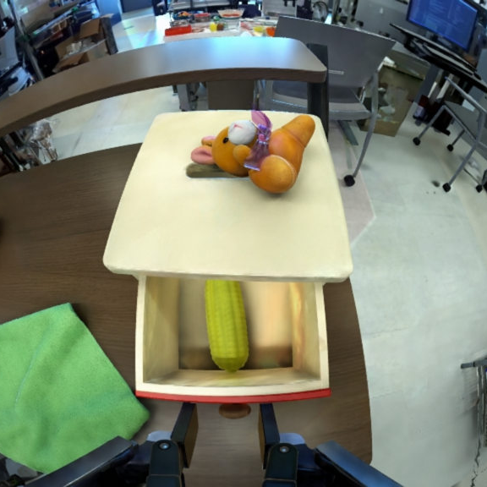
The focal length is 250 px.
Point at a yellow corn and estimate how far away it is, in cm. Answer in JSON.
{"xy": [228, 316], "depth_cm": 18.6}
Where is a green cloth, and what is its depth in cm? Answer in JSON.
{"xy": [34, 418], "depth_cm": 15.1}
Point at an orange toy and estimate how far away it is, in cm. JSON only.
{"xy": [272, 162], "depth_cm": 11.6}
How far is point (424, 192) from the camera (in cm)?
123.3
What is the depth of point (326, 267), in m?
0.131
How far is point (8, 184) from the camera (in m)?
0.320
